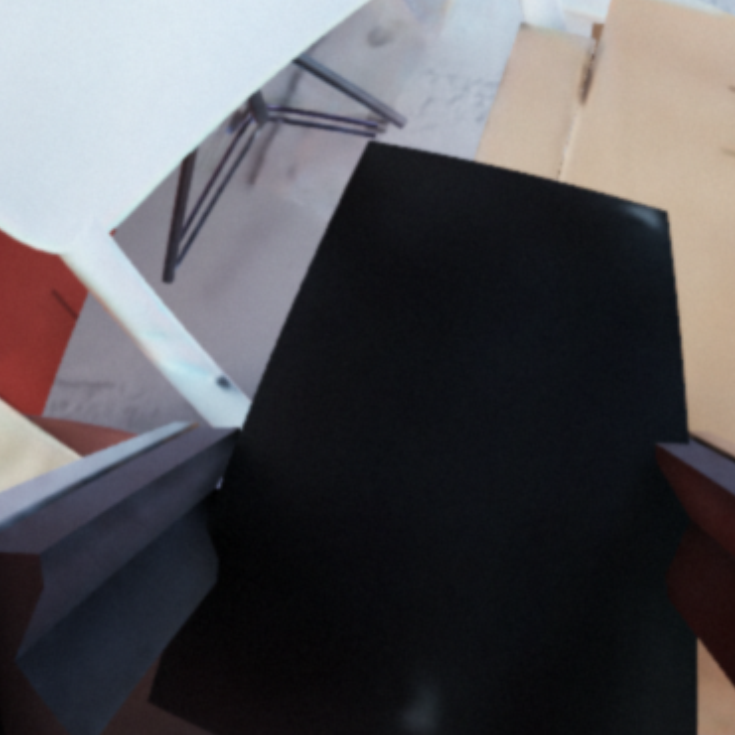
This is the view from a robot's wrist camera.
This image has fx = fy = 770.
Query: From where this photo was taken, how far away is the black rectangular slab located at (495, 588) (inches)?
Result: 4.0
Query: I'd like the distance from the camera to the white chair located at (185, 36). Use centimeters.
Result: 35.9
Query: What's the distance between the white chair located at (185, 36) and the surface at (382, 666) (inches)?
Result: 13.7
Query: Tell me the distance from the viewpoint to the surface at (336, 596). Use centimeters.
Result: 10.4
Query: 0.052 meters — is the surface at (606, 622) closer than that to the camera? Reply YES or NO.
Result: NO
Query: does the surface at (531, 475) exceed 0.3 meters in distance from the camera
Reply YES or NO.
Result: NO
